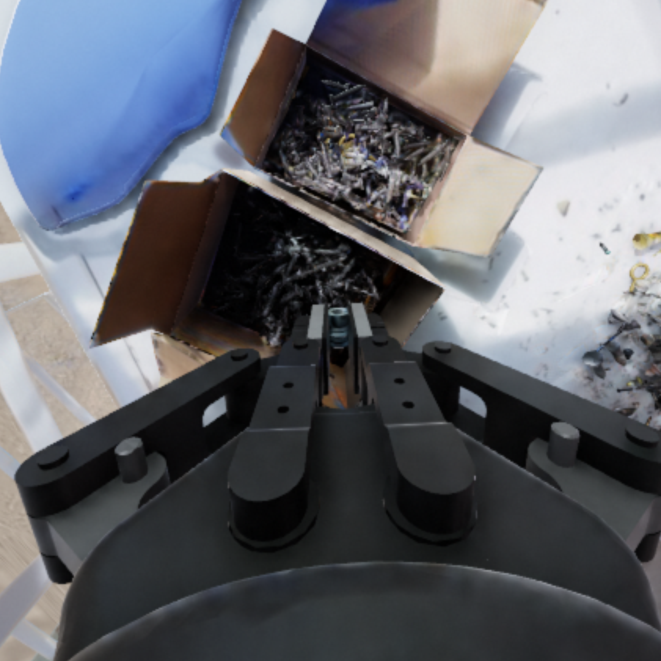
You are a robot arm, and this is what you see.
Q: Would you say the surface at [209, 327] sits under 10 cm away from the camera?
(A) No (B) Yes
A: (A)
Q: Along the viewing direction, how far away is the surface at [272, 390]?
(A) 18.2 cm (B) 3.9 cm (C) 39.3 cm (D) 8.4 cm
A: (D)
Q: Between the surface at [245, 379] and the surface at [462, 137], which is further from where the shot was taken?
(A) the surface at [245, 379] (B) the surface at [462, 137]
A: (B)
